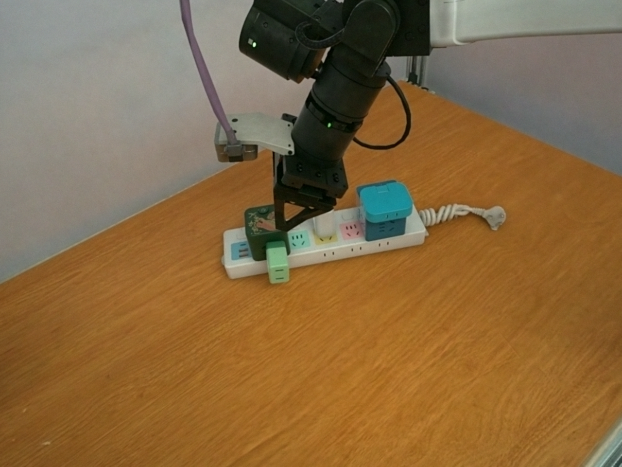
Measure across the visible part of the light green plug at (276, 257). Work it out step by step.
Actual size ≈ 5.7 cm
Opposite edges: (275, 241), (280, 282)
Size in pixels = √((280 − 275)² + (282 − 241)²) = 41 px
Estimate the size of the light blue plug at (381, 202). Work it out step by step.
Actual size ≈ 6.7 cm
Opposite edges: (361, 206), (411, 197)
Size in pixels = √((411 − 361)² + (206 − 197)²) = 51 px
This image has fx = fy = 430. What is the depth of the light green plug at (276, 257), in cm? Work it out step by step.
Depth = focal length × actual size / size in pixels = 430 × 5.7 / 41 = 59.8 cm
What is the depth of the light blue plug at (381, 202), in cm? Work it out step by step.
Depth = focal length × actual size / size in pixels = 430 × 6.7 / 51 = 56.5 cm
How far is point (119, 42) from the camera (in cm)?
62.1
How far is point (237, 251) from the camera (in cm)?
63.9
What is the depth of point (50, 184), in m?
0.671
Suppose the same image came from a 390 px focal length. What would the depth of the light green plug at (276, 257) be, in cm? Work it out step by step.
Depth = focal length × actual size / size in pixels = 390 × 5.7 / 41 = 54.2 cm
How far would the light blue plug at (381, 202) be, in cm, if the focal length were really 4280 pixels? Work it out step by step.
Depth = focal length × actual size / size in pixels = 4280 × 6.7 / 51 = 562.3 cm
